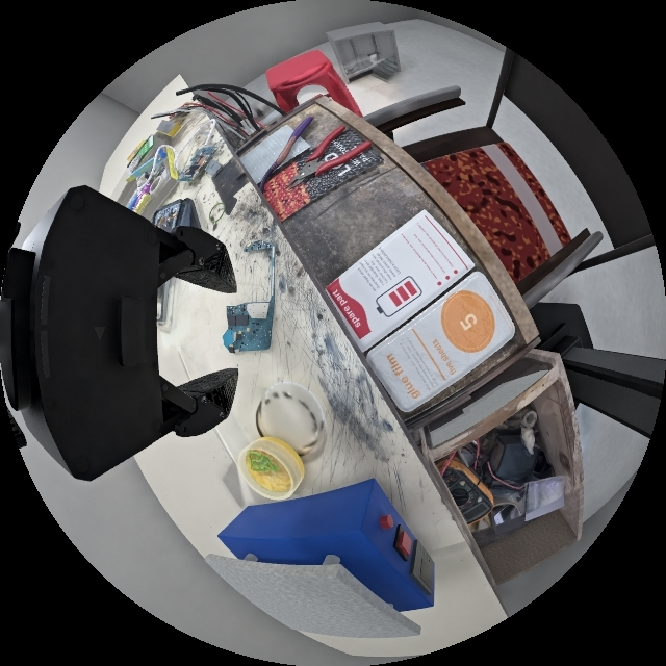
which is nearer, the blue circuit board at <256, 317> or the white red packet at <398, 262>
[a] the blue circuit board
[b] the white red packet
[a]
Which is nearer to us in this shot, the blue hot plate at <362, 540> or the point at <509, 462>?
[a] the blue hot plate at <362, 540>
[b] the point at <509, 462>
[a]
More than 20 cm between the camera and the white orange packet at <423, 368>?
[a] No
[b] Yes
[b]
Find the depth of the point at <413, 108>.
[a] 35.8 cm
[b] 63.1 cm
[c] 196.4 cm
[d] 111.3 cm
[a]
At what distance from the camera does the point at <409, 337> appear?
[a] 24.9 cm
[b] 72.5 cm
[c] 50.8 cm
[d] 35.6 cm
[a]
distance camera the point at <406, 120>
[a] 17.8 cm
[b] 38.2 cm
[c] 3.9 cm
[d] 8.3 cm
[b]
